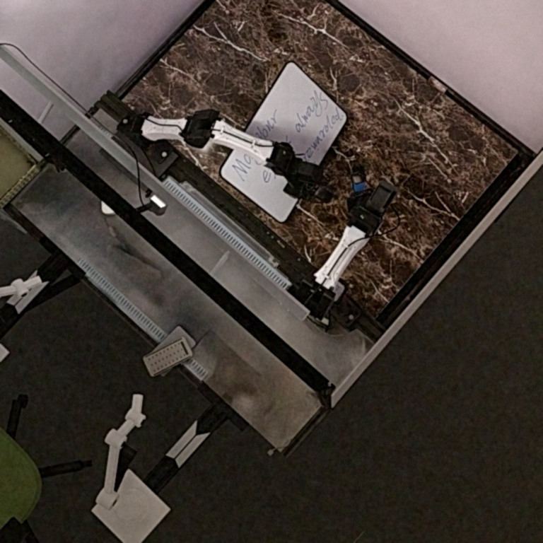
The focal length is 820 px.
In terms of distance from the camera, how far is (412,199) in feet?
8.520

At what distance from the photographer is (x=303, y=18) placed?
8.985 feet

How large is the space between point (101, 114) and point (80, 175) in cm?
108.7

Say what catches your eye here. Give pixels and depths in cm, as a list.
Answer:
- beige perforated slab (164, 353): 253.8 cm

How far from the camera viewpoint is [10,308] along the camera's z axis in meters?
2.608

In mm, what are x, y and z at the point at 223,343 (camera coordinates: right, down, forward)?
(-150, 223, 2551)

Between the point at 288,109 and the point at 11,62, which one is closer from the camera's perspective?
the point at 11,62

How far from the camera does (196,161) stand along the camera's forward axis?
267.2 centimetres

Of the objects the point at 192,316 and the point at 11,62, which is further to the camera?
the point at 192,316

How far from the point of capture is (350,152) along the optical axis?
8.662 ft

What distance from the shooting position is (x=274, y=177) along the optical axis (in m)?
2.526

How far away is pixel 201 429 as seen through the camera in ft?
8.179

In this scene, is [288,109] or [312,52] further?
[312,52]

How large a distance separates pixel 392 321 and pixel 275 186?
559 mm

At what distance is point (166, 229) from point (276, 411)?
676 millimetres

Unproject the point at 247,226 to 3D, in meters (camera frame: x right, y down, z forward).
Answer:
(-0.078, -0.144, 2.628)

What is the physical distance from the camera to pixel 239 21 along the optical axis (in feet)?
9.038

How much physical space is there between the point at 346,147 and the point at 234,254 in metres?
0.969
